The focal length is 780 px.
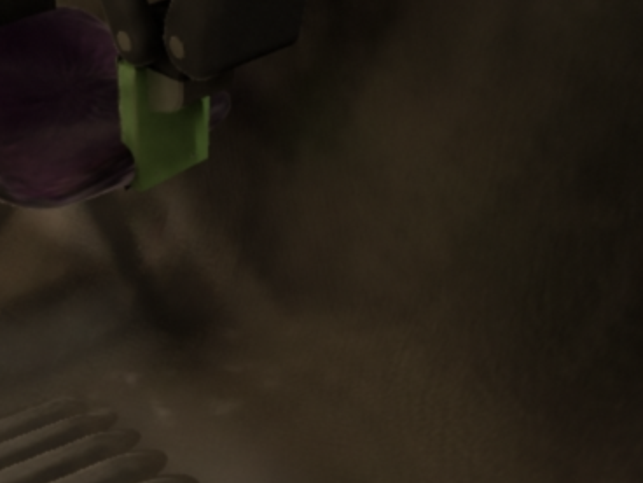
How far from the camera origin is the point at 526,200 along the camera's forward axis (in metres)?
0.133

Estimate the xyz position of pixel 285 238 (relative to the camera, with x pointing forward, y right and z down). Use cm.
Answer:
(21.6, -1.0, -0.1)

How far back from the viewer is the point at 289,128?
20.1 cm

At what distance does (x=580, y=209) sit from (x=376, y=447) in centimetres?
6.1

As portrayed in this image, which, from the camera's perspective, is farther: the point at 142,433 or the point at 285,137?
the point at 285,137

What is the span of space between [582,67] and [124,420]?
0.442 feet

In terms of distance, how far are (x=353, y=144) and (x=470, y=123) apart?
0.039 metres

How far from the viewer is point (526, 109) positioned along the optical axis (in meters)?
0.132

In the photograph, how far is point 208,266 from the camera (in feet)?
0.818

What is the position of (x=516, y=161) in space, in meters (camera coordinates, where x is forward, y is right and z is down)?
(0.136, 0.034, -0.014)

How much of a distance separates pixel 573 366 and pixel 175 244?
169 millimetres

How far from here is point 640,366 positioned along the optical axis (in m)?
0.096

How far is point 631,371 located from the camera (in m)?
0.098

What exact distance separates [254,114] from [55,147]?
0.056 meters

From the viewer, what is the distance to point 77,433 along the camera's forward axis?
188 mm

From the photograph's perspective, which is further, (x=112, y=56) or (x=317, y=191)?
(x=112, y=56)

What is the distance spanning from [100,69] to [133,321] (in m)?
0.079

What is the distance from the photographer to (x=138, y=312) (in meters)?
0.246

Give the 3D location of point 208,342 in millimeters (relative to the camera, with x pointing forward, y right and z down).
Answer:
(234, -34, 30)

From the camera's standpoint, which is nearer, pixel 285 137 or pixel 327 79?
pixel 327 79

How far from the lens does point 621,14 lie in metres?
0.112
